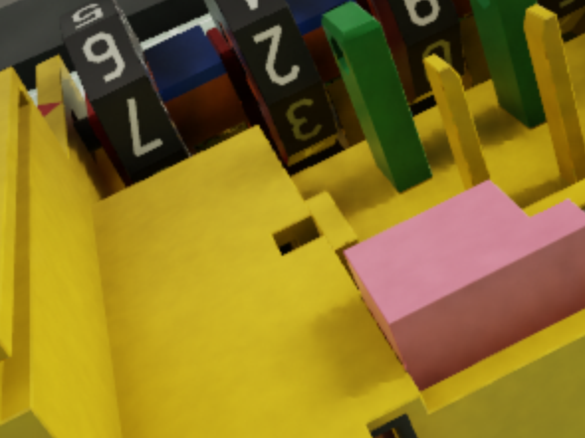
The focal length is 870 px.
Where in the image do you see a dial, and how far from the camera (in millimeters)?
[262, 14], 221 millimeters

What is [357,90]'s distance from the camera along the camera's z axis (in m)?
0.18

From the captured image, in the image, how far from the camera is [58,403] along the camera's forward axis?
118mm

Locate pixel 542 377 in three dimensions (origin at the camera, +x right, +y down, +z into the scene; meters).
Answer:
(0.037, 0.023, 0.129)

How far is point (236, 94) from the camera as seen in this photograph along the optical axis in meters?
0.24

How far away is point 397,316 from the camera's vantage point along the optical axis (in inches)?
4.85

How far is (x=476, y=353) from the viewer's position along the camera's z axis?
130mm

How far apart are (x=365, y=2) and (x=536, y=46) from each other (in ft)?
0.30

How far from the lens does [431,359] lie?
0.13m

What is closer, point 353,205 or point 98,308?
point 98,308

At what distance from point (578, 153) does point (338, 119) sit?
89 mm

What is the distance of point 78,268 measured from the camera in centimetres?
16.7

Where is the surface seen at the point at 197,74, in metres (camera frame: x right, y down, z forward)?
(-0.026, -0.039, 0.234)

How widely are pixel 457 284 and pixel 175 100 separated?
0.13 m

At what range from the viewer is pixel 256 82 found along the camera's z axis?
0.22 metres

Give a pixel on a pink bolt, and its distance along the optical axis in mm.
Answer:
(504,288), 125 mm

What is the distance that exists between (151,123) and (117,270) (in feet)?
0.18
